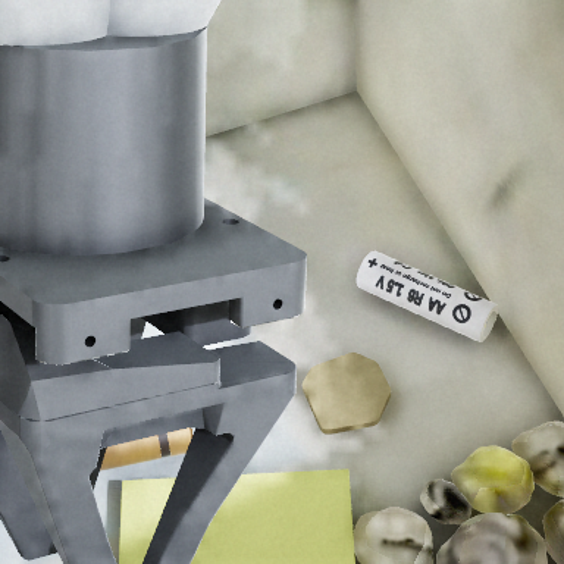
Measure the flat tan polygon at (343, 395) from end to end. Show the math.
True span ≈ 2.7 cm
Edges: (310, 408), (386, 380)
Apparent span = √((386 - 310)² + (408 - 380)²) = 81 px
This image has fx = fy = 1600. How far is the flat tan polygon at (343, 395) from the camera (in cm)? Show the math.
Depth = focal length · true span / apparent span = 1600 · 2.7 / 81 = 53.3 cm
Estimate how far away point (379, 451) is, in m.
0.52
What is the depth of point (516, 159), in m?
0.50
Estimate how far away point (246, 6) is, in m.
0.58
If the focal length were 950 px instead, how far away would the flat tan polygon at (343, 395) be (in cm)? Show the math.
Depth = focal length · true span / apparent span = 950 · 2.7 / 81 = 31.7 cm
